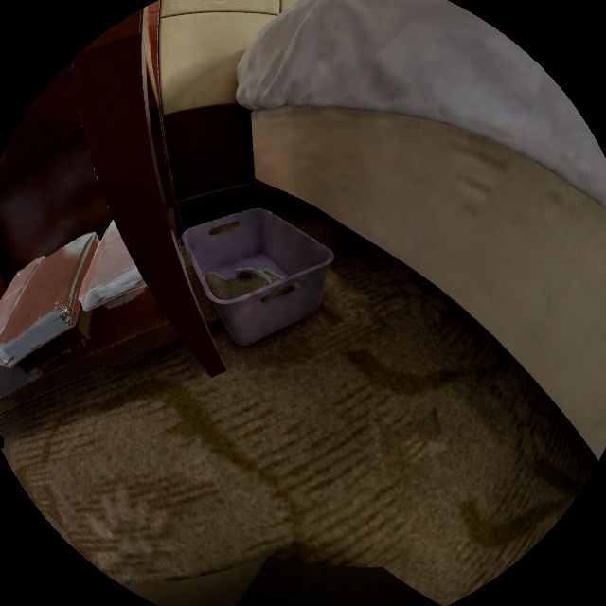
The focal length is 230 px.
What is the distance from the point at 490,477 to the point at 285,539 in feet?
0.765

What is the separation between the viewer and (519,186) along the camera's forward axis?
9.5cm

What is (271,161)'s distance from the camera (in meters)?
0.407

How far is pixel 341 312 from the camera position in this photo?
0.343 m

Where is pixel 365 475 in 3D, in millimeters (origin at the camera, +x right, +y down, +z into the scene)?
(62, 171, 178)

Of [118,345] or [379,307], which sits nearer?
[118,345]

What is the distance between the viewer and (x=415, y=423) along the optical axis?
0.215 m

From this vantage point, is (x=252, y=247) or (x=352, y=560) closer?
(x=352, y=560)

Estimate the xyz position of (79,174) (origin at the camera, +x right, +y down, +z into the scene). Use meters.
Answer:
(-0.483, -0.276, 0.272)

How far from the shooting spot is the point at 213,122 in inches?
16.69

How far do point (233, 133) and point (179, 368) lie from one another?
563 millimetres

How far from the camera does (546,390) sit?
10.6cm

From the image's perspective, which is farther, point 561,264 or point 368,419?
point 368,419

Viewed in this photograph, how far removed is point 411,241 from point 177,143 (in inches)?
22.39

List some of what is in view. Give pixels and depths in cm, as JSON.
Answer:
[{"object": "purple basket", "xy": [245, 326], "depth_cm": 26.4}]

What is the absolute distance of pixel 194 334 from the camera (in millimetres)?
208

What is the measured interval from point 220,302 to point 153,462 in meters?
0.199

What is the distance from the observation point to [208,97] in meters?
0.368
